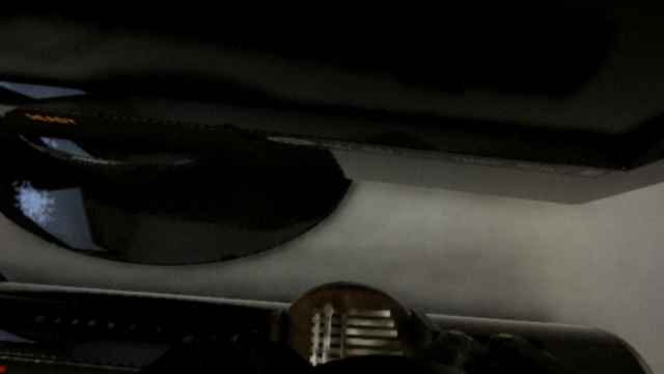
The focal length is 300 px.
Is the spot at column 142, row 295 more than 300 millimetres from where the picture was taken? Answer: no
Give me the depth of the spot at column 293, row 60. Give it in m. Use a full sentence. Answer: Seen from the camera, the spot at column 293, row 60 lies at a depth of 0.133 metres.
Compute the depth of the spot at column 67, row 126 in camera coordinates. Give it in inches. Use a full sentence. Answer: The spot at column 67, row 126 has a depth from the camera of 8.7 inches.
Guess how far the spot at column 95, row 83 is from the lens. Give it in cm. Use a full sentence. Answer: The spot at column 95, row 83 lies at roughly 17.8 centimetres from the camera.
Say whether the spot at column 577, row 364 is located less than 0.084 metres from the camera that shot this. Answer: no
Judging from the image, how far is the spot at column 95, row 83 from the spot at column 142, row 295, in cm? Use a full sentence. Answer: distance from the spot at column 95, row 83 to the spot at column 142, row 295 is roughly 15.5 centimetres
